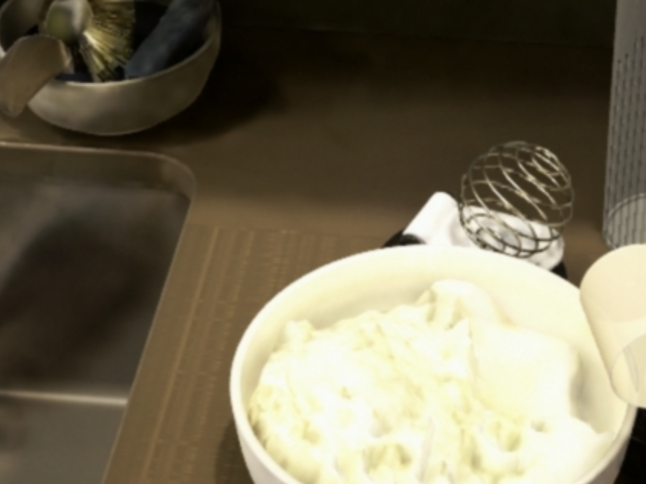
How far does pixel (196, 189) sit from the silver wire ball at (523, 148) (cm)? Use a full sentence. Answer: The segment joining the silver wire ball at (523, 148) and pixel (196, 189) has a length of 20 cm.
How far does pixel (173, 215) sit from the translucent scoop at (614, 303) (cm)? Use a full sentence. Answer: The segment joining the translucent scoop at (614, 303) and pixel (173, 215) has a length of 35 cm.
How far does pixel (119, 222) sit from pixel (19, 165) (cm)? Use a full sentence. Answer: The segment joining pixel (19, 165) and pixel (119, 222) has a length of 6 cm.
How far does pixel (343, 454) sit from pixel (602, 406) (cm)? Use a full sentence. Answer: The segment joining pixel (602, 406) and pixel (343, 454) has a length of 13 cm.
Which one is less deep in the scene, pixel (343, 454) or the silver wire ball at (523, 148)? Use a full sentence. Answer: Of pixel (343, 454) and the silver wire ball at (523, 148), the shallower in depth is pixel (343, 454).
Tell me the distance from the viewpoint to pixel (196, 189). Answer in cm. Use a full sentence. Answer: The range from the camera to pixel (196, 189) is 88 cm.
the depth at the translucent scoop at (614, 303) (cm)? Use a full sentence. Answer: The distance from the camera to the translucent scoop at (614, 303) comes out to 64 cm.
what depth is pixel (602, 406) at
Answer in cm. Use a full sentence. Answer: The photo places pixel (602, 406) at a depth of 70 cm.
